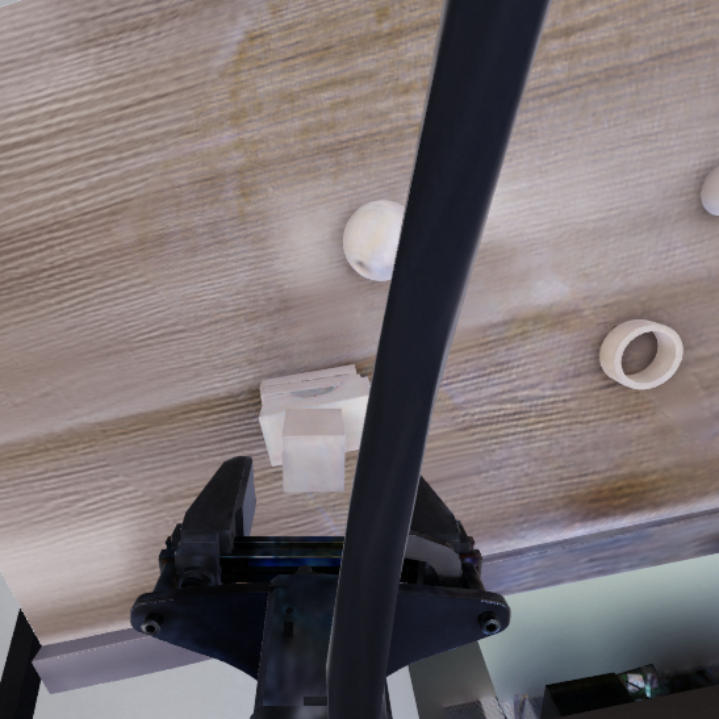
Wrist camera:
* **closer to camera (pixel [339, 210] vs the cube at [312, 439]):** The cube at [312, 439].
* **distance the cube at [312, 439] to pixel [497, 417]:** 6.1 inches.
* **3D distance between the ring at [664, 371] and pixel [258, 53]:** 11.9 inches.
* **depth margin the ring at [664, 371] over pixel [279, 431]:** 2.5 inches.
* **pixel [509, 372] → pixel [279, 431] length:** 6.2 inches.
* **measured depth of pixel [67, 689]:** 12.8 inches.
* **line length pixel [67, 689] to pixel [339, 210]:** 16.2 inches.
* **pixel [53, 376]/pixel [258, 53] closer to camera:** Pixel [258, 53].
